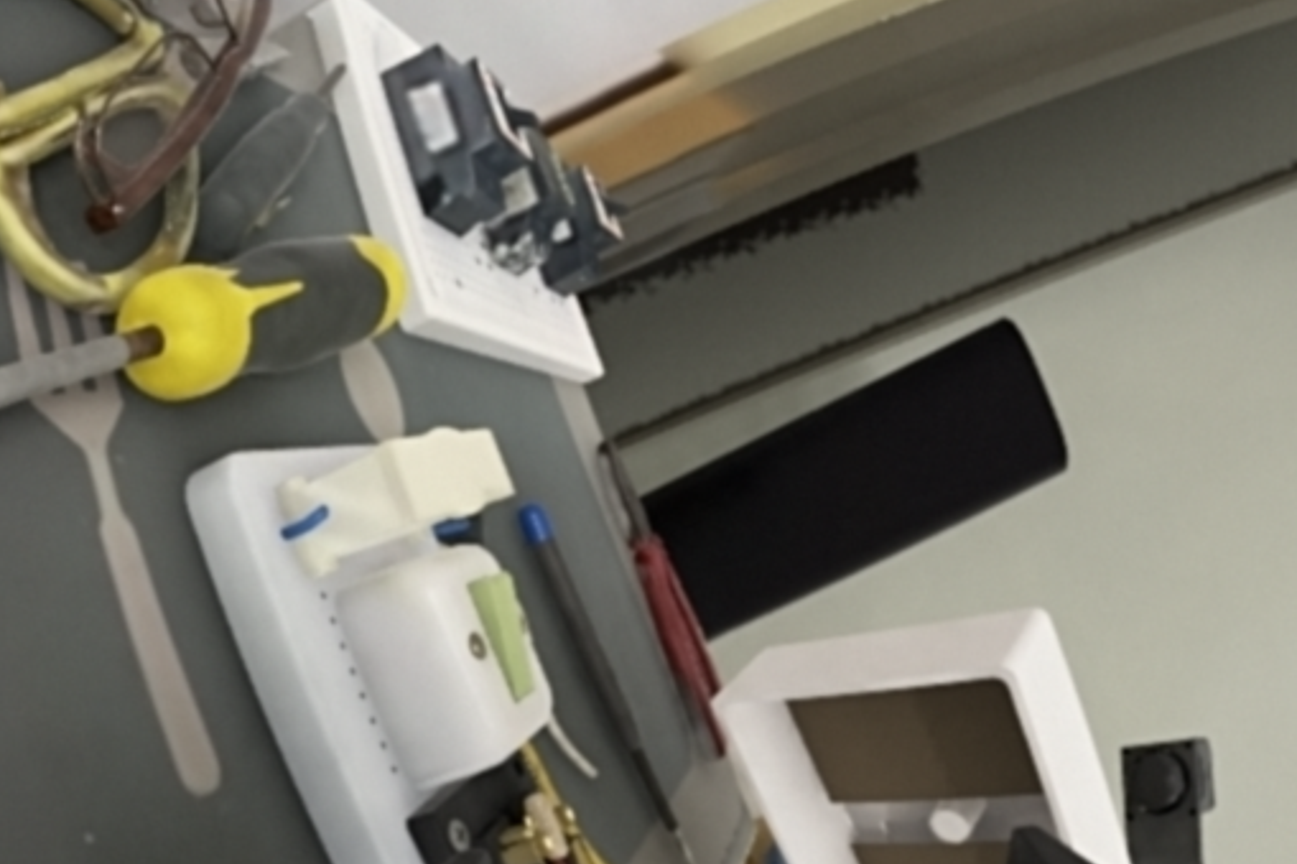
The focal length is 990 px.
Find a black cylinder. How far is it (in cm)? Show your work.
Location: (849, 467)
Endpoints: (823, 405), (896, 555)
Size in the image = √((896 − 823)² + (555 − 405)²) = 167 px
Real size ≈ 19.6 cm
Depth = focal length × real size / size in the image = 990 × 19.6 / 167 = 116.2 cm
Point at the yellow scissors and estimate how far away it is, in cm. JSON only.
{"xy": [16, 228], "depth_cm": 16.9}
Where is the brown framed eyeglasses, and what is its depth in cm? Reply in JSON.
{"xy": [171, 121], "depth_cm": 21.2}
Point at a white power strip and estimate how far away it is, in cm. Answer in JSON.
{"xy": [439, 689], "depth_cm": 23.2}
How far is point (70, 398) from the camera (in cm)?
18.5
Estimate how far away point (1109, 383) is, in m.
1.832
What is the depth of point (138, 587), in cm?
18.8
